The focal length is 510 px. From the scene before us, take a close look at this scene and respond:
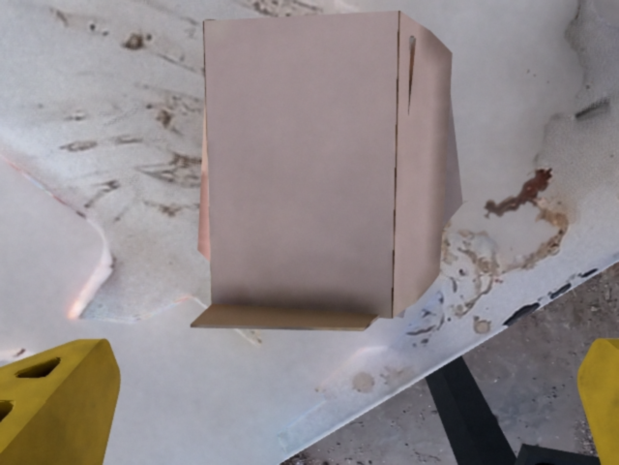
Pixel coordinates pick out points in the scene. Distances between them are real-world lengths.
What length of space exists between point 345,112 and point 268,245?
4.8cm

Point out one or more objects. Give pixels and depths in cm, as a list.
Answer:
- small brown cardboard box (339, 98): 14.8 cm

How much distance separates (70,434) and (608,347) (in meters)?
0.096

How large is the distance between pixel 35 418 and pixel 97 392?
0.020 meters

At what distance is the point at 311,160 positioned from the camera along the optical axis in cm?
15.4

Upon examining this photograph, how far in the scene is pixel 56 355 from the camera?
0.090 meters

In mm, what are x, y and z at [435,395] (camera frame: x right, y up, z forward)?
(164, -211, 663)

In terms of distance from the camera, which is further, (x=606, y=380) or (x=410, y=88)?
(x=410, y=88)

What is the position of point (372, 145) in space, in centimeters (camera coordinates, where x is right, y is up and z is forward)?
(1.9, 2.5, 15.0)

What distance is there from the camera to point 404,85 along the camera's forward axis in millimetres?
147

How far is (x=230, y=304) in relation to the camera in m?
0.172

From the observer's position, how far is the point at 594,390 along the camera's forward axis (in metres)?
0.099

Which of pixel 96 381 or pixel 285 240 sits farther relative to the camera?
pixel 285 240

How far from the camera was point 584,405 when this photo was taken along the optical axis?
10.3 cm

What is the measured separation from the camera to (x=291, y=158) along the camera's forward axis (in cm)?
15.5

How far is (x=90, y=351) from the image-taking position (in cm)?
9.1

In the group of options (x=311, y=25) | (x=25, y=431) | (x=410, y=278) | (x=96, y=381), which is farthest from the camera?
(x=410, y=278)

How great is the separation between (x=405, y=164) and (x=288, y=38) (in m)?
0.050
